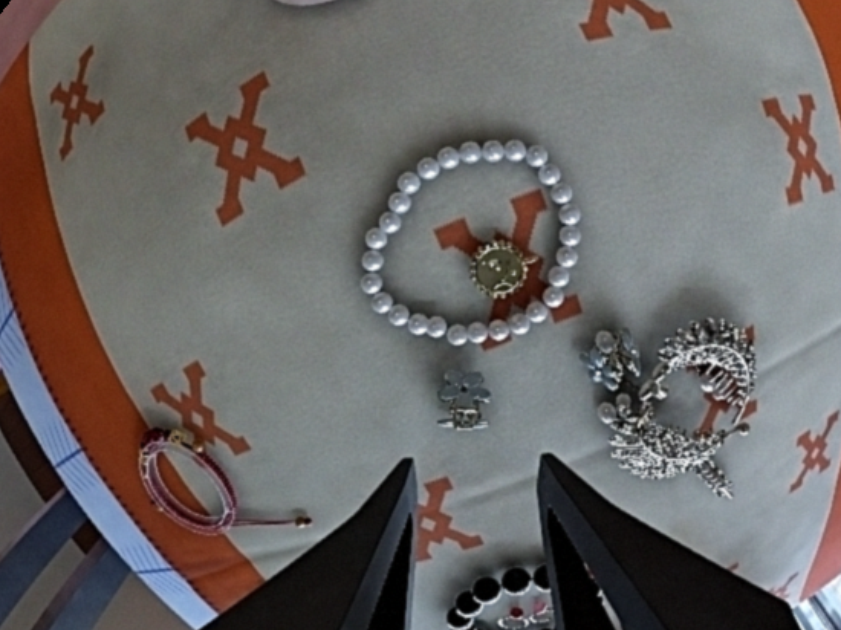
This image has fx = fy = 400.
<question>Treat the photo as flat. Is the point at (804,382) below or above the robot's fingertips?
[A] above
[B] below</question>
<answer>A</answer>
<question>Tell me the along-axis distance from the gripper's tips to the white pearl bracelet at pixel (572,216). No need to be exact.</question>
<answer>2 in</answer>
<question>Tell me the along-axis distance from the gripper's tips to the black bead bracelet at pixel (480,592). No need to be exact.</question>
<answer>1 in</answer>
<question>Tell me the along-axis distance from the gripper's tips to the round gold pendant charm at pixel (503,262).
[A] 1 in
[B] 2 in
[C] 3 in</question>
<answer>B</answer>
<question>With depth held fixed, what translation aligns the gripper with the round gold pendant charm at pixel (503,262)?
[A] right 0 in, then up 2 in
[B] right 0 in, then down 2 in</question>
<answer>A</answer>
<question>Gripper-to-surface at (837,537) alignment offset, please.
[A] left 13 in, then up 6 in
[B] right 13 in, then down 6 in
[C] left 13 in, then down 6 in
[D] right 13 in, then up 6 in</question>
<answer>B</answer>
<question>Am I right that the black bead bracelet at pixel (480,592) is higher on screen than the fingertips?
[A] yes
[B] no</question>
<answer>B</answer>
